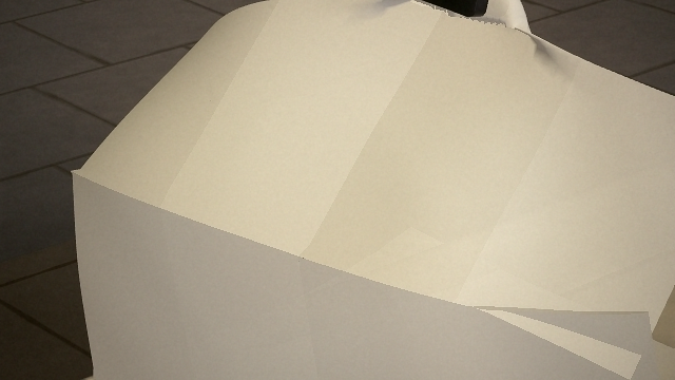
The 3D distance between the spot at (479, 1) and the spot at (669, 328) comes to 0.18 m.
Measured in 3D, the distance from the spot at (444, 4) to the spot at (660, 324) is 0.17 m.
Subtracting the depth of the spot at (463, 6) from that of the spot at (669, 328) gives 0.13 m.
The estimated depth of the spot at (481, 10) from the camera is 0.55 m.
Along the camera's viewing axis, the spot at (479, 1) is 0.55 m out.
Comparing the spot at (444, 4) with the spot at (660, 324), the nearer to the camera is the spot at (444, 4).
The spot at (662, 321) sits 0.68 m from the camera.
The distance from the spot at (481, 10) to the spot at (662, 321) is 0.17 m.
